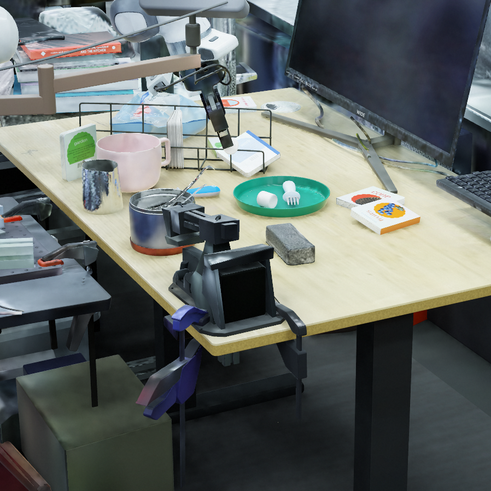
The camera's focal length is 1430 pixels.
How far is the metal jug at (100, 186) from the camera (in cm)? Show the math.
True span: about 7.1 cm
Endpoints: (82, 186), (120, 186)
Apparent span = 120 - 82 = 38 px
Distance from the camera = focal length * true span / apparent span = 1430 * 7.1 / 38 = 267.2 cm
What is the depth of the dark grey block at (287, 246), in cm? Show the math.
True span: about 5.8 cm
Endpoints: (278, 255), (301, 233)
Apparent span = sqrt((301 - 278)^2 + (255 - 233)^2) = 32 px
Distance from the camera = focal length * true span / apparent span = 1430 * 5.8 / 32 = 259.2 cm
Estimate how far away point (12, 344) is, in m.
3.474
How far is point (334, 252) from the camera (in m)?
2.499
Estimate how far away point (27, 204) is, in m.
2.750
